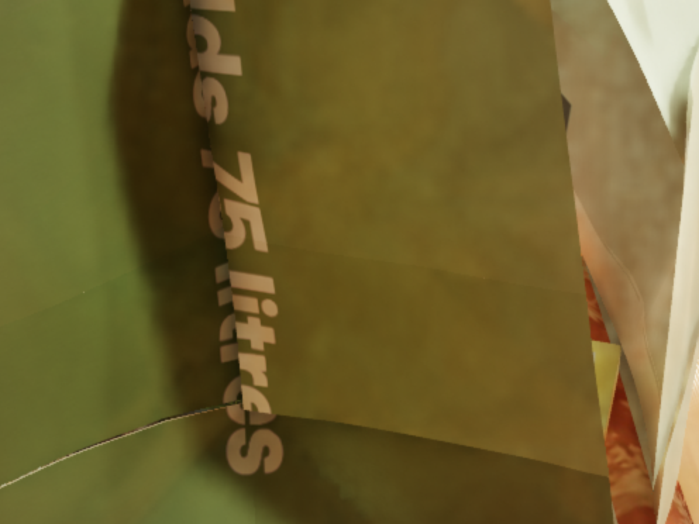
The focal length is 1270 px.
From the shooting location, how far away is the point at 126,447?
504 millimetres

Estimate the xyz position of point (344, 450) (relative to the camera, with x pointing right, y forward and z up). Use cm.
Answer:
(-0.2, 51.4, -7.6)

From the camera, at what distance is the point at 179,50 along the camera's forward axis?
1.501 feet

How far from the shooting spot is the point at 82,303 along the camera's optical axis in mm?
452

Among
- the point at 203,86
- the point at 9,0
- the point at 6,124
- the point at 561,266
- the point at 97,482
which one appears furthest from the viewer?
the point at 97,482

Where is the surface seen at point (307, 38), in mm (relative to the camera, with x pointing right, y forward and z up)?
(-14, 436, 77)

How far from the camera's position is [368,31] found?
418 mm

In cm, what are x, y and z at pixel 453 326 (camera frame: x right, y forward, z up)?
(3.7, 45.5, -2.3)

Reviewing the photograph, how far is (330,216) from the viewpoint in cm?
46.2

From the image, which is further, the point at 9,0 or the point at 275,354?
the point at 275,354

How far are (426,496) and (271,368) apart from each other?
0.080 m

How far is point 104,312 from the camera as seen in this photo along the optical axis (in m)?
0.463

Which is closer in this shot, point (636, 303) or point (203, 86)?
point (203, 86)

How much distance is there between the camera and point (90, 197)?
43.6cm

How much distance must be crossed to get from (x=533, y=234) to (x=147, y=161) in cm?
14.2

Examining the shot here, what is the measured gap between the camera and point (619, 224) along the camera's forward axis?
0.738m

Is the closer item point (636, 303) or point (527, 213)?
point (527, 213)

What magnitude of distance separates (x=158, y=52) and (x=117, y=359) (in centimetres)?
11.8

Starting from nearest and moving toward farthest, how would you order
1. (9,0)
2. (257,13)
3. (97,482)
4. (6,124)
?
(9,0)
(6,124)
(257,13)
(97,482)

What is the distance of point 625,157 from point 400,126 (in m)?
0.337

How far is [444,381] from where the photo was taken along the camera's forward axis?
0.470 m

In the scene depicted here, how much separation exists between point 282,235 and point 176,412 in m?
0.091

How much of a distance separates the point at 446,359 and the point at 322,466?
0.089 metres
